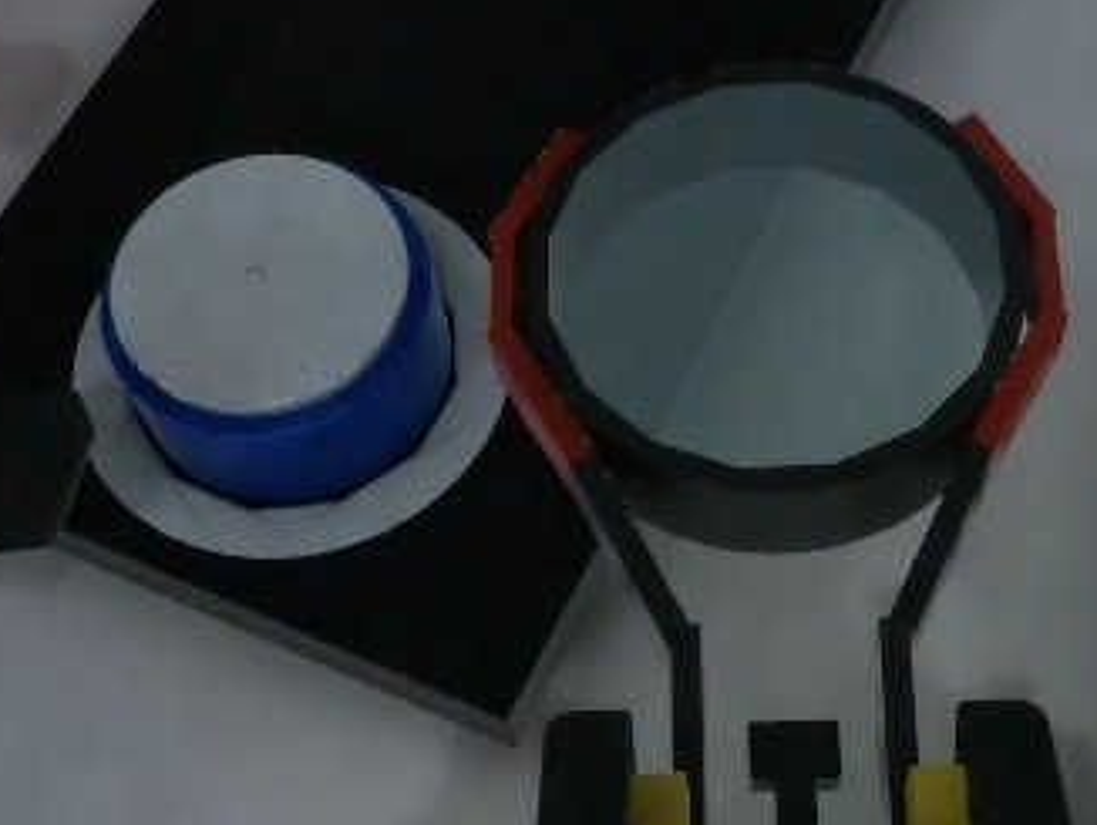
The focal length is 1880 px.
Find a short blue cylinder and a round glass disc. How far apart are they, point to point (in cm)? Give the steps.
Short blue cylinder: at (317, 324), depth ~ 24.2 cm
Round glass disc: at (853, 365), depth ~ 19.4 cm
Gap in the image plane ~ 6.6 cm
Depth gap = 24.2 - 19.4 = 4.8 cm
Straight-line distance = sqrt(gap in the image plane**2 + depth gap**2) = sqrt(6.6**2 + 4.8**2) = 8.2 cm
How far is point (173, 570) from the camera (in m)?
0.25
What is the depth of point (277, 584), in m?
0.25
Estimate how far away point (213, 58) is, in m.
0.29
